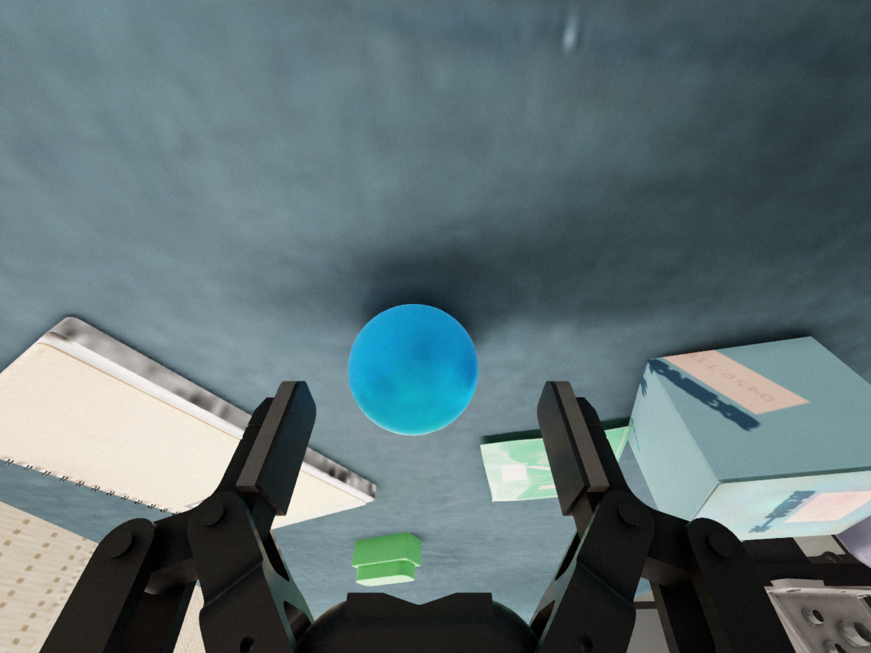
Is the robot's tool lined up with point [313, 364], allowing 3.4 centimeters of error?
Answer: No
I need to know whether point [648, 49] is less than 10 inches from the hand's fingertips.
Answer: Yes
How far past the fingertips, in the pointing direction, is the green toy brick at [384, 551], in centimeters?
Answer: 1.6
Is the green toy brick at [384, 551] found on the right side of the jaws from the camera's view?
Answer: No
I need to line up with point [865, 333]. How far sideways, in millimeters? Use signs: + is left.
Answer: -205
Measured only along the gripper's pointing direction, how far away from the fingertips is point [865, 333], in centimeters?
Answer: 3.3
